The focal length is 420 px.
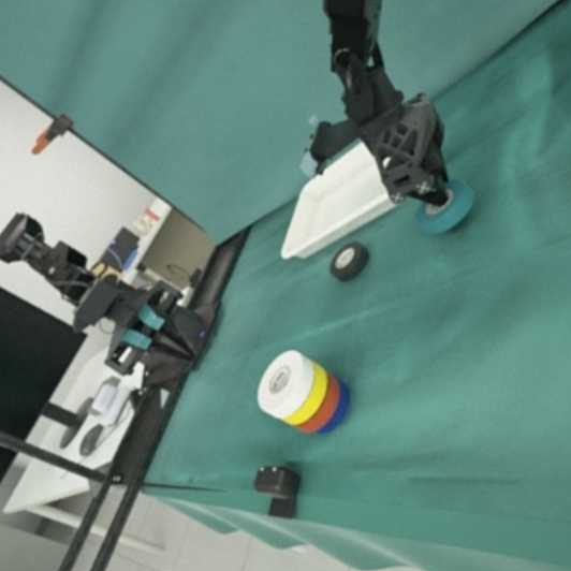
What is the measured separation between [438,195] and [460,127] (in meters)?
0.223

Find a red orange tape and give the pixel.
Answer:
(330, 395)

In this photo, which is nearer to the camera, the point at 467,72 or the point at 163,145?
the point at 467,72

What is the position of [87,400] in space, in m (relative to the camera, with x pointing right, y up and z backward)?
(-0.755, -0.439, -1.590)

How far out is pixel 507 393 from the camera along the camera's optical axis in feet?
1.215

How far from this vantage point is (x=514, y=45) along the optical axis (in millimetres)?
691

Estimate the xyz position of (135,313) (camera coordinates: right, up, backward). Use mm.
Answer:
(-220, -42, -617)

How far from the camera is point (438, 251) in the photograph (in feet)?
1.786

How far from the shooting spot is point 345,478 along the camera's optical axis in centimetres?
44.9

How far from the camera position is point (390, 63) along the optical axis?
0.797 metres

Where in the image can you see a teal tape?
(460, 200)

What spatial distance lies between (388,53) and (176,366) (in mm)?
771

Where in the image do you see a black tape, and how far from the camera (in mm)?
[338, 268], 667 mm

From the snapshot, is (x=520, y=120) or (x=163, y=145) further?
(x=163, y=145)

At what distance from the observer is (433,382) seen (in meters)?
0.435

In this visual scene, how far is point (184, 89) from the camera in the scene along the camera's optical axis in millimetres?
946

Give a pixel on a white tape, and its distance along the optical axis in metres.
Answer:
(269, 388), 0.499 metres

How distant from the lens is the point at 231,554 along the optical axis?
1.610 m

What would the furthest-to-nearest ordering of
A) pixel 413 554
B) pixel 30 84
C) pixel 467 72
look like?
pixel 30 84 > pixel 467 72 > pixel 413 554

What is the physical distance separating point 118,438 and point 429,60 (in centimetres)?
112.2

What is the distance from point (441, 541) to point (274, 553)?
132.8cm
